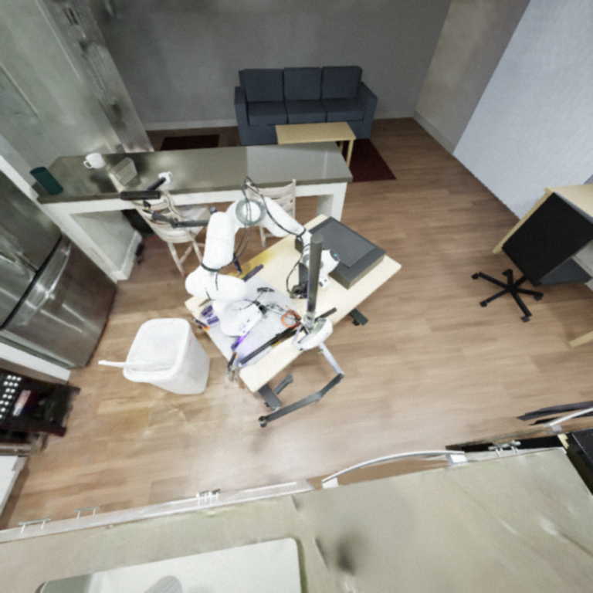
The depth of the dark teal tumbler at [49, 182] is 1.6 m.
The distance from the camera to the white dustbin at [197, 357] comes out to 1.7 m.
The white dustbin at [197, 357] and the dark teal tumbler at [49, 182] sit about 1.6 m from each other.
From where the picture was taken, the refrigerator freezer drawer at [61, 313] is about 1.7 m away.
